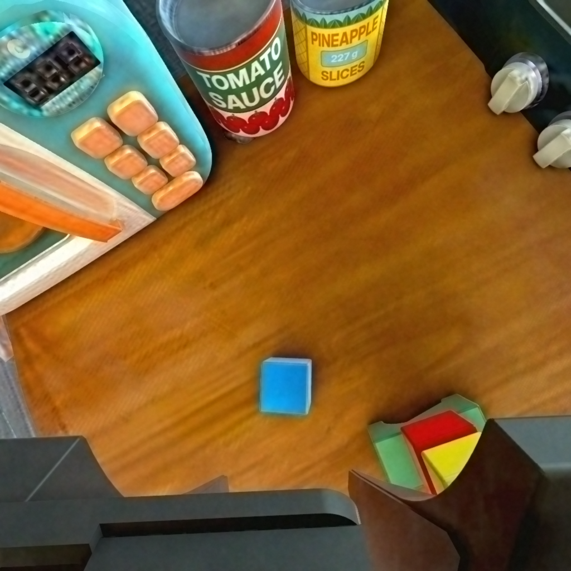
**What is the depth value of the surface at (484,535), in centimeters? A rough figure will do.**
About 5 centimeters

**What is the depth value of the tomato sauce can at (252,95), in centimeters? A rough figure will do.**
About 20 centimeters

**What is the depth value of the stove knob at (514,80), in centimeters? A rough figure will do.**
About 19 centimeters

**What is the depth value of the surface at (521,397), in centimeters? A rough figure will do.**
About 20 centimeters

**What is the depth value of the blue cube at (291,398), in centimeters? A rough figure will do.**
About 19 centimeters

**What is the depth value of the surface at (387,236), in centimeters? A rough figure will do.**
About 22 centimeters

